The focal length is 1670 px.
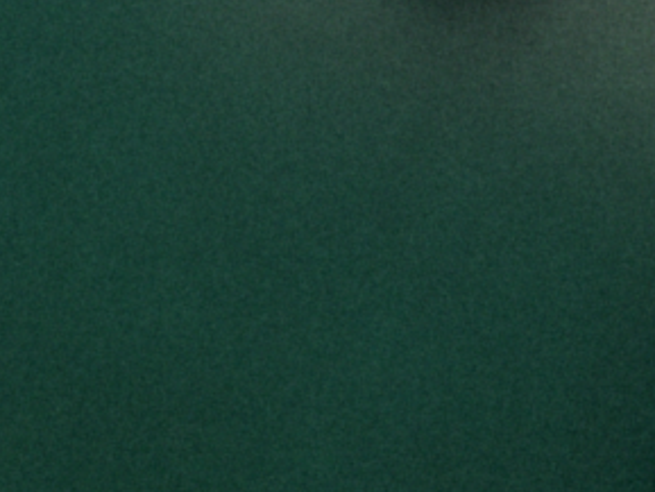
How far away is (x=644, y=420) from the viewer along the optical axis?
0.486 ft

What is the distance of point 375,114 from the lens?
15.3cm

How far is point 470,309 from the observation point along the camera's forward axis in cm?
14.9

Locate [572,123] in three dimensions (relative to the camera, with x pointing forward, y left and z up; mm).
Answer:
(154, -22, 11)

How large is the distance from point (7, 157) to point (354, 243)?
32mm

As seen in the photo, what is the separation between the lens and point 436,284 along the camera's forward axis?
0.150m

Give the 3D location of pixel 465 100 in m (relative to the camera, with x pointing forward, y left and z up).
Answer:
(0.154, -0.013, 0.013)

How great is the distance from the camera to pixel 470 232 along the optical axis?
0.151m

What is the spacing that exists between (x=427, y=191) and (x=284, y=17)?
0.021m

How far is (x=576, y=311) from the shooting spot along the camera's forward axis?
0.150 meters

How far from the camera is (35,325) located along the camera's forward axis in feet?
0.476

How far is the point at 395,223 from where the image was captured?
0.151 metres

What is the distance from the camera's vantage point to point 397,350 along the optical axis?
148 mm

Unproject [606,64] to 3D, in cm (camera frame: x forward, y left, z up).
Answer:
(15.6, -2.6, 1.7)

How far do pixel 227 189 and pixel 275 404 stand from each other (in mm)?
20

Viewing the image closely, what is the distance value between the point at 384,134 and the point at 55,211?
0.100ft
